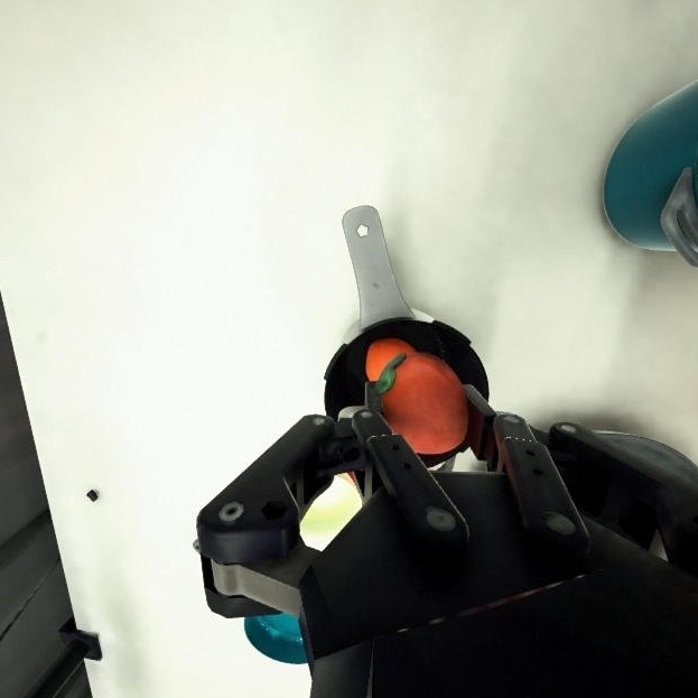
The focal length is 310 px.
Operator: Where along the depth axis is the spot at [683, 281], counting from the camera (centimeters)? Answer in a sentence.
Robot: The z-distance from the camera to the spot at [683, 281] is 26.4 centimeters.
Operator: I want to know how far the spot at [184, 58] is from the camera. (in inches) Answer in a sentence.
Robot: Relative to the camera, the spot at [184, 58] sits at a depth of 9.2 inches.
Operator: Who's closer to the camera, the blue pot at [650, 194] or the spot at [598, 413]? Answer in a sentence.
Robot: Looking at the blue pot at [650, 194] and the spot at [598, 413], the camera sits closer to the blue pot at [650, 194].
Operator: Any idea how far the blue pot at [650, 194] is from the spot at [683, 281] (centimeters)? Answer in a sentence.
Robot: Taking depth into account, the blue pot at [650, 194] and the spot at [683, 281] are 11.8 centimeters apart.
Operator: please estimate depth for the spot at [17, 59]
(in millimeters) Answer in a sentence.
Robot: In this image, the depth of the spot at [17, 59] is roughly 236 millimeters.
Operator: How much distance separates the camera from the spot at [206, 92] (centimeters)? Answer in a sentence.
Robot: From the lens, the spot at [206, 92] is about 23.8 centimeters away.
